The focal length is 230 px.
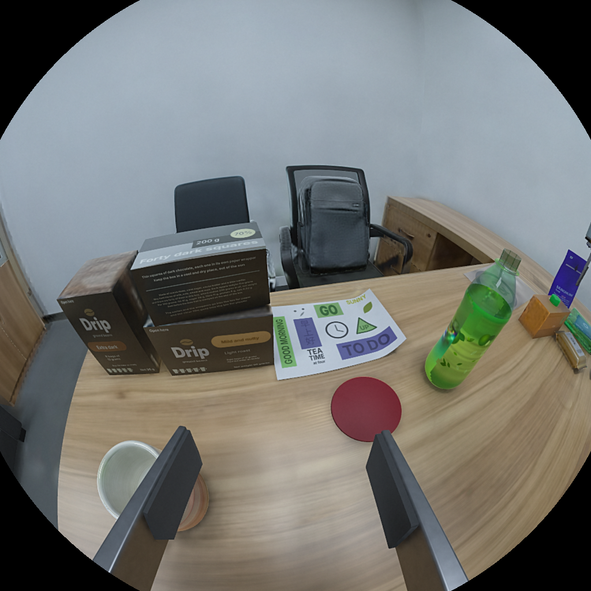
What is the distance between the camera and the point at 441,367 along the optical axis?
238mm

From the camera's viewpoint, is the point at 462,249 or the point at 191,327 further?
the point at 462,249

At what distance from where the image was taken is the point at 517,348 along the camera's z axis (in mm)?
294

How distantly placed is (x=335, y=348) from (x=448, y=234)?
828mm

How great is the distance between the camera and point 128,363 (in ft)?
0.80

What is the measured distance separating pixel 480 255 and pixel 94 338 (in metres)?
1.06

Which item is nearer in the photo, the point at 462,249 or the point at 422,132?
the point at 462,249

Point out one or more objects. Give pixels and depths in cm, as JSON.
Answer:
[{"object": "green plastic drink bottle", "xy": [491, 300], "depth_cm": 16.8}, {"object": "dark grey box", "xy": [175, 287], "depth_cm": 19.3}, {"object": "red round coaster", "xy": [351, 414], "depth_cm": 23.4}, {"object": "white sticker sheet", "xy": [358, 337], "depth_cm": 33.2}, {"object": "dark brown box", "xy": [248, 326], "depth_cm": 23.4}, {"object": "orange-brown box", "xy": [535, 320], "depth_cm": 30.3}]

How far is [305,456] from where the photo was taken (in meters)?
0.20

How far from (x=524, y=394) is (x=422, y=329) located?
0.23m

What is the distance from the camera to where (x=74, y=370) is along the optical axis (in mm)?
937

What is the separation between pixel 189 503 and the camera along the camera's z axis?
0.12 m

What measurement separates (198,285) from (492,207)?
1.42 meters

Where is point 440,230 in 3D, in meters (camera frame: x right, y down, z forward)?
(0.630, -0.282, 0.835)

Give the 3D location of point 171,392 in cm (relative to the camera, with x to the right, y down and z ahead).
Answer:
(-15.8, 12.4, 24.7)

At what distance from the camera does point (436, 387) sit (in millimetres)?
258

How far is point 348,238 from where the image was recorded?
39.64 inches
